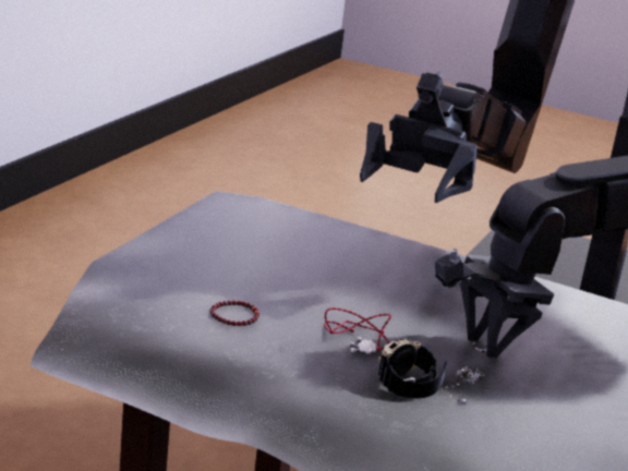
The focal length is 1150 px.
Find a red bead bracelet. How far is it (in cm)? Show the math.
Position in the image: (231, 302)
Endpoints: (210, 312), (258, 312)
Span in pixels = 258 - 210 = 48 px
True span ≈ 6.0 cm
Distance from the camera = focal length × true span / span in pixels = 1150 × 6.0 / 48 = 143.8 cm
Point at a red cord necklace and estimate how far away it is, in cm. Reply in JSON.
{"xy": [371, 347], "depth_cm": 138.1}
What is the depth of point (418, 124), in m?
1.507
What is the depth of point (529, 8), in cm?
172.8
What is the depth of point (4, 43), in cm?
260.9
